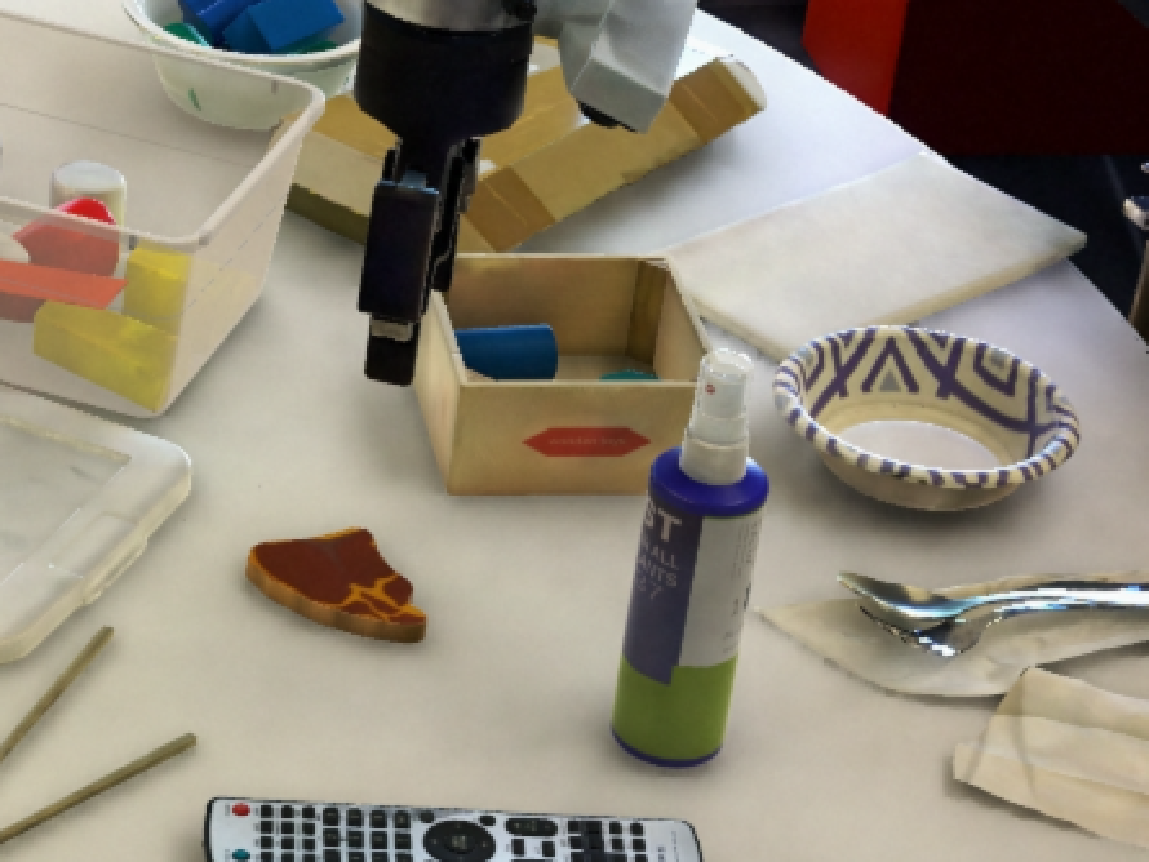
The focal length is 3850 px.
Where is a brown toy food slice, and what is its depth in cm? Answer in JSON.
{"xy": [326, 594], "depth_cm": 176.0}
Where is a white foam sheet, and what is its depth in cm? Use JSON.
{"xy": [930, 261], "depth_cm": 208.5}
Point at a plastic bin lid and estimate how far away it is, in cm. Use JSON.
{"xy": [34, 496], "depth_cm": 181.9}
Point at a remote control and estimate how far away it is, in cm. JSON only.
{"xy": [290, 847], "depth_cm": 158.0}
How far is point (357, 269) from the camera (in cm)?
205.2
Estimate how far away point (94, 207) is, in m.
1.97
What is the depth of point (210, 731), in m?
1.68
